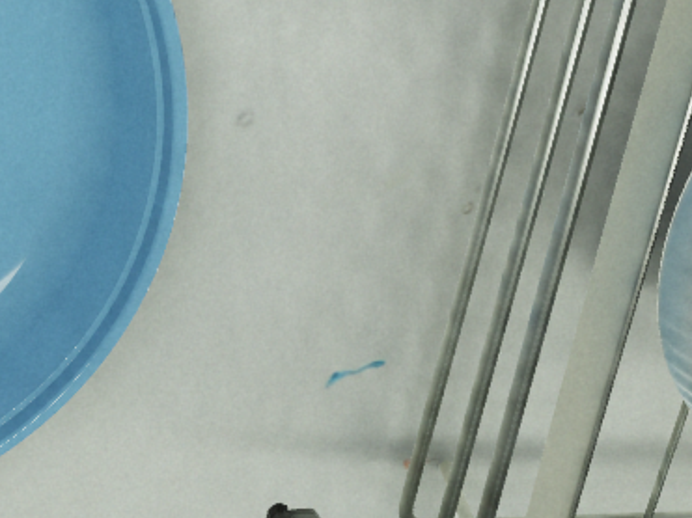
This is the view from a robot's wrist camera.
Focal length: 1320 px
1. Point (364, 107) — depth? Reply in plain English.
The distance from the camera to point (364, 107) is 31.3 centimetres.
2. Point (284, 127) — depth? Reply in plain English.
The distance from the camera to point (284, 127) is 31.0 centimetres.
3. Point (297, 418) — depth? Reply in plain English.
The distance from the camera to point (297, 418) is 35.2 centimetres.
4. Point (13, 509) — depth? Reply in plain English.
The distance from the camera to point (13, 509) is 34.0 centimetres.
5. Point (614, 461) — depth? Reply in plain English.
The distance from the camera to point (614, 461) is 39.0 centimetres.
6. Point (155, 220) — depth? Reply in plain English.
The distance from the camera to point (155, 220) is 28.2 centimetres.
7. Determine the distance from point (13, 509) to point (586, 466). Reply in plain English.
A string stretched from point (13, 509) to point (586, 466) would measure 17.1 centimetres.
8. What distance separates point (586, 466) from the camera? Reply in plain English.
Point (586, 466) is at a depth of 23.1 centimetres.
